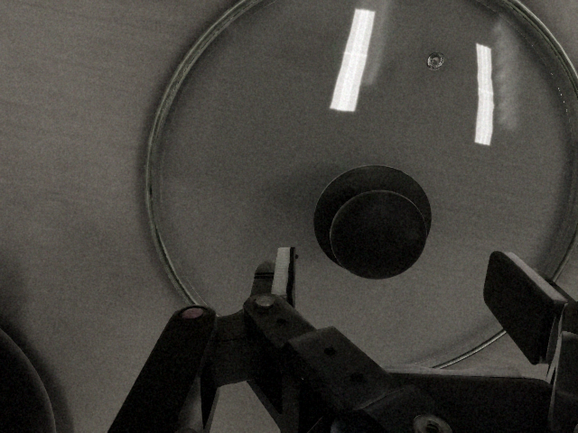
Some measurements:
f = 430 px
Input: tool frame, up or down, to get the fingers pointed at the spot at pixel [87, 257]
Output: down
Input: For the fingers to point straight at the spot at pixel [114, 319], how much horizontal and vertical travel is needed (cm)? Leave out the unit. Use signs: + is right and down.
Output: (-15, 9)
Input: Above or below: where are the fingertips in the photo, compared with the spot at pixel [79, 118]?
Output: below
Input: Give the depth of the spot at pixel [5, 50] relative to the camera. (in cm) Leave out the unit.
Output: 23
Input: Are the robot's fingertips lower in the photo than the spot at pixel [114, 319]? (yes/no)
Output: no
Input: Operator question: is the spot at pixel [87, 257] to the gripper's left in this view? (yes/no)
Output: yes
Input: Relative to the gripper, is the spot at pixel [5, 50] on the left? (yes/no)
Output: yes
